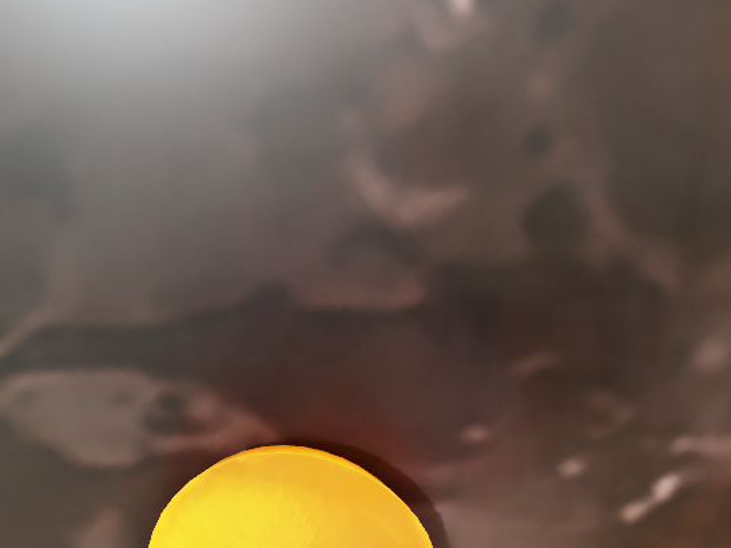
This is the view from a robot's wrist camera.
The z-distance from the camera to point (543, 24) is 101 mm.
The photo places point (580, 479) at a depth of 123 mm.
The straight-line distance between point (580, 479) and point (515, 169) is 54 mm.
